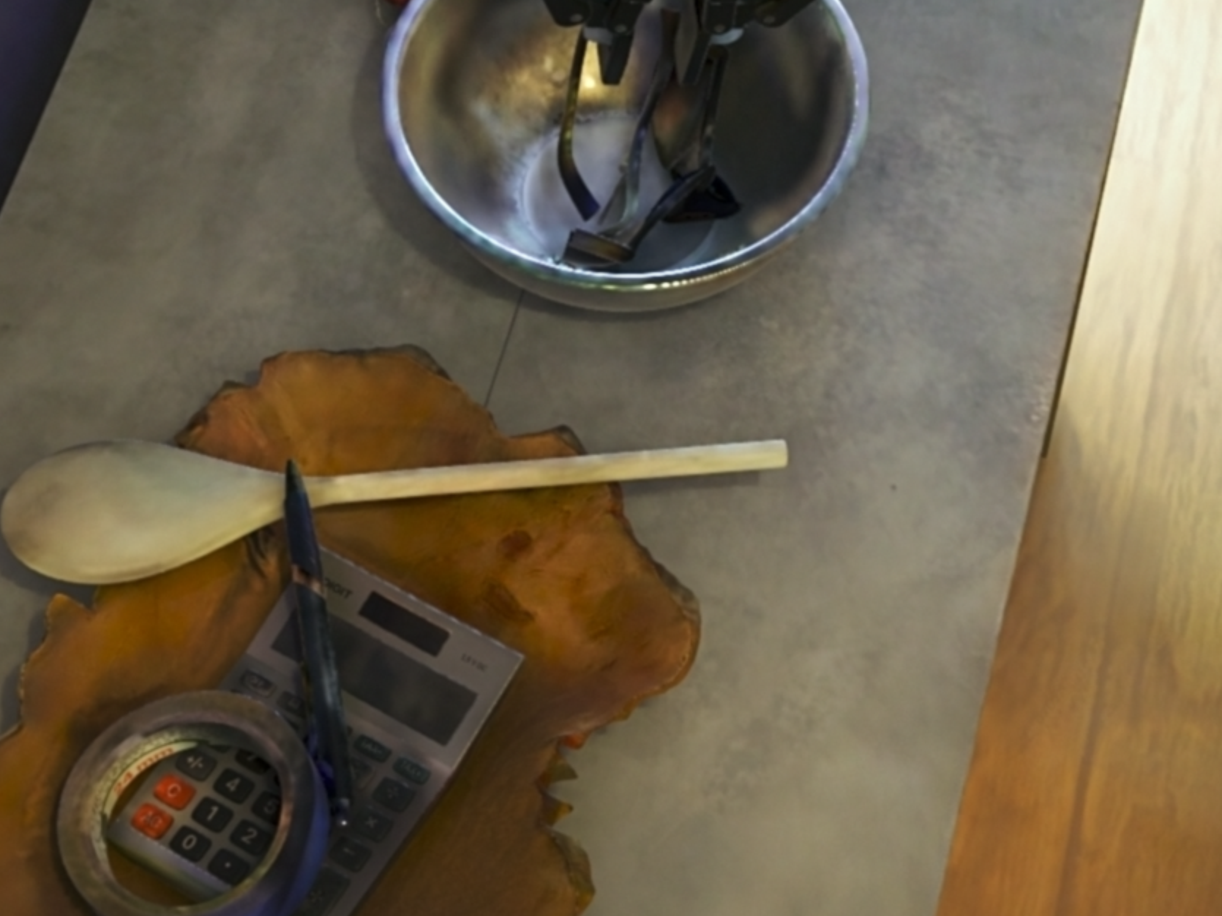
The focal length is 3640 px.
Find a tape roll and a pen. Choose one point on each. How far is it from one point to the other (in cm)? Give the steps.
Tape roll: at (218, 713), depth ≈ 133.5 cm
Pen: at (328, 746), depth ≈ 133.9 cm
Offset in the image plane ≈ 4.2 cm
Depth offset = 133.9 - 133.5 = 0.4 cm
Total distance = √(offset in the image plane² + depth offset²) = √(4.2² + 0.4²) = 4.2 cm
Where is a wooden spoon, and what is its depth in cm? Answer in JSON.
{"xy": [84, 496], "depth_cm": 139.4}
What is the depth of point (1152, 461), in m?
2.357
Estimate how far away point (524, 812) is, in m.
1.329
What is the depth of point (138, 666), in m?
1.377
